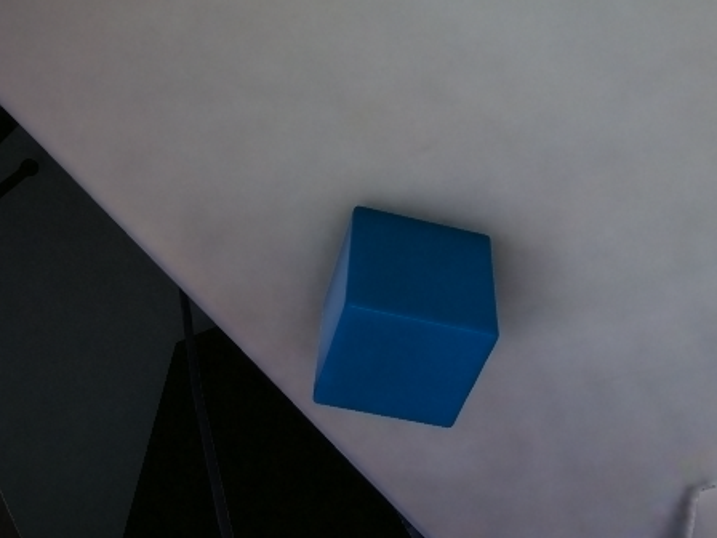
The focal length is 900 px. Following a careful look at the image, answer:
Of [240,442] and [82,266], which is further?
[82,266]

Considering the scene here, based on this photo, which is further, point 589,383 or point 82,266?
point 82,266

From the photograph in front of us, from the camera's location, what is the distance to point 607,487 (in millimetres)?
417

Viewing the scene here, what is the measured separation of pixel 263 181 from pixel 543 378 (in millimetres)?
145

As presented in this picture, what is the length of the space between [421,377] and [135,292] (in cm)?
117.9

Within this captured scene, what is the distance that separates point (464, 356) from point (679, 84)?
108 mm

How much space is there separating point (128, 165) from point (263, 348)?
0.096 metres

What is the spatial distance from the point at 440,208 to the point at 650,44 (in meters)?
0.089

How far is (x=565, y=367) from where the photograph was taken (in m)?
0.363

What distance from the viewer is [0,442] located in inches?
66.92

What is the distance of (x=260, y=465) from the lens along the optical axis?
3.653 ft

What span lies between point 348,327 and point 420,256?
0.036 m

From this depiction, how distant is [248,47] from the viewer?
27.2 cm

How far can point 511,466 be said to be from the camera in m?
0.411

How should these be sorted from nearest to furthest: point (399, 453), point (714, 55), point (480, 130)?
point (714, 55), point (480, 130), point (399, 453)

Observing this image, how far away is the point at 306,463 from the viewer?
1.072m

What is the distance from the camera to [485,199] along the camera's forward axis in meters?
0.307

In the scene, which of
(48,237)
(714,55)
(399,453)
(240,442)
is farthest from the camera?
(48,237)

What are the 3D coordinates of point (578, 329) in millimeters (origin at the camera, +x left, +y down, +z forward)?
(-86, 23, 348)

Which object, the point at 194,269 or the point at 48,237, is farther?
the point at 48,237

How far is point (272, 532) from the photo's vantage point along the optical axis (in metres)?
1.028

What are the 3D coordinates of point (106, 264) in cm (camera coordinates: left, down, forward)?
(37.7, -0.6, 138.0)

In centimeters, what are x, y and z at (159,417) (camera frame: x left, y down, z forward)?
(27.9, 20.7, 129.4)
